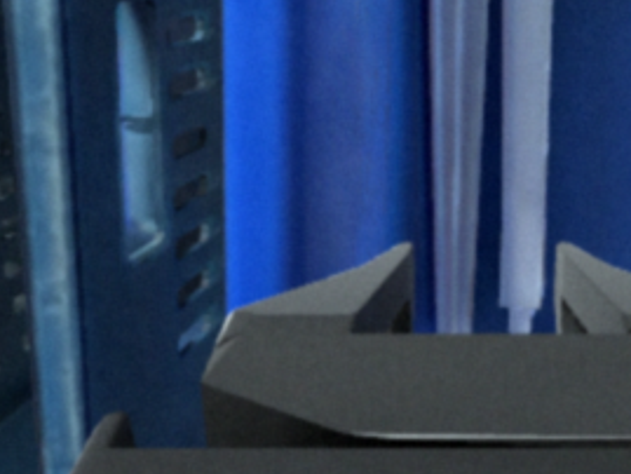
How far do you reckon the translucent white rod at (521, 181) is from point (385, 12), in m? 0.057 metres
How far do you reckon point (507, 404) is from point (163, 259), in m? 0.235 metres
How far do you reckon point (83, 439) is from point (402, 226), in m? 0.118 metres
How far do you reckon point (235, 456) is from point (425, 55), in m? 0.166 metres
